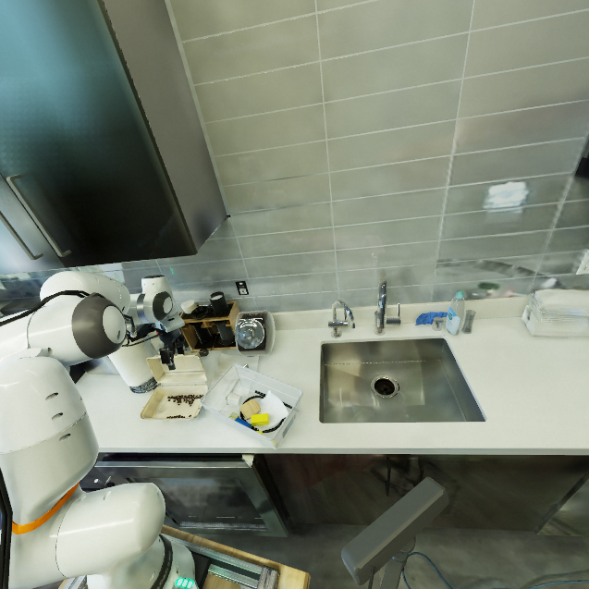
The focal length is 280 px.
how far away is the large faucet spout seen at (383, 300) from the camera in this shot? 97.5 centimetres
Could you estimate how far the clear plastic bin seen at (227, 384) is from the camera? 111.1 centimetres
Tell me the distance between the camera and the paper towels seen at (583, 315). 104.2 centimetres
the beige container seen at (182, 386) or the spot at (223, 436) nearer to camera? the spot at (223, 436)
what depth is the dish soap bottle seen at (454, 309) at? 116.1 centimetres
